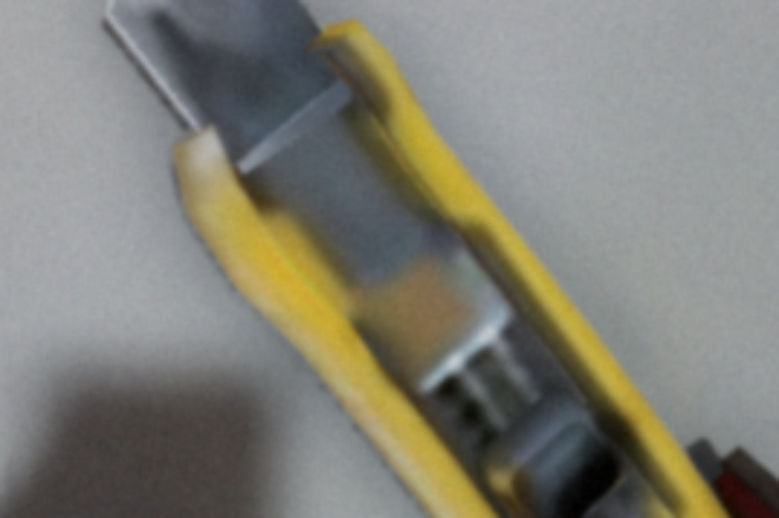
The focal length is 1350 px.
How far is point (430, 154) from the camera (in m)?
0.175
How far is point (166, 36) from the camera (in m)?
0.168
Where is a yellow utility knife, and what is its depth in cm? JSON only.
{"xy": [514, 478], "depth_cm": 17.8}
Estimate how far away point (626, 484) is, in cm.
19.2
